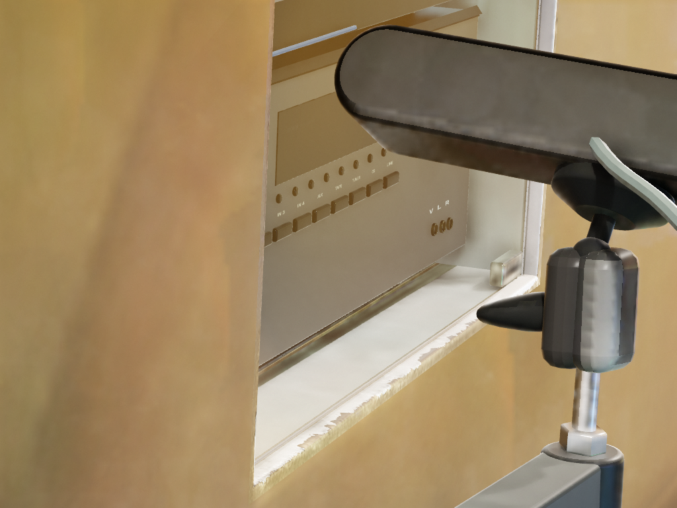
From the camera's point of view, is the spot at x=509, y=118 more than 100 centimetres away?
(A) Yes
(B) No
(B)
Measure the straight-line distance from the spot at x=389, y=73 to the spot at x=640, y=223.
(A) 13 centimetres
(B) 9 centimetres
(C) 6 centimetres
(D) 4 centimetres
(B)
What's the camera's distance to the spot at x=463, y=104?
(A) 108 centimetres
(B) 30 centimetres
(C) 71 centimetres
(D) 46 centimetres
(C)
